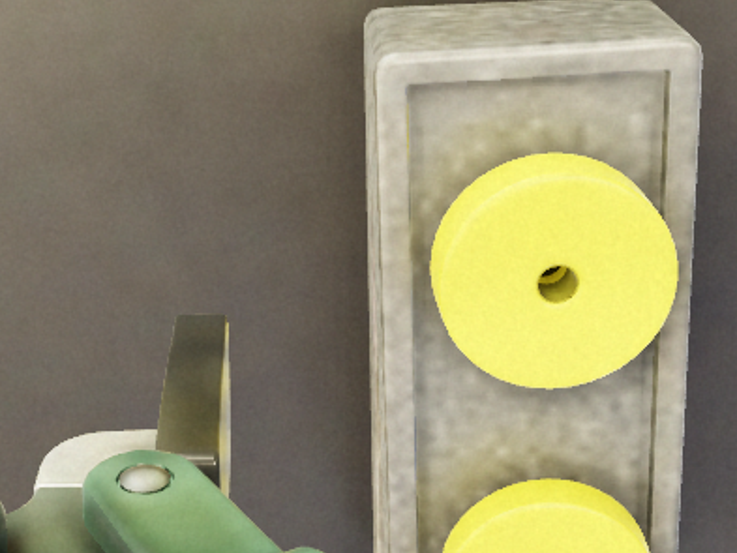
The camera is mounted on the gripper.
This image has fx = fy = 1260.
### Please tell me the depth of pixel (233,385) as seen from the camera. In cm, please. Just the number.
27

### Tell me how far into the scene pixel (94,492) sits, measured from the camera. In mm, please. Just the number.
115

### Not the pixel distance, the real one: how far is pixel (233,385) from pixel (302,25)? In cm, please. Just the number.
8

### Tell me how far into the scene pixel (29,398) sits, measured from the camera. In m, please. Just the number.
0.27

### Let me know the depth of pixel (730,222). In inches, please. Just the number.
11

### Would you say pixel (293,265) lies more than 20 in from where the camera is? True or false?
false

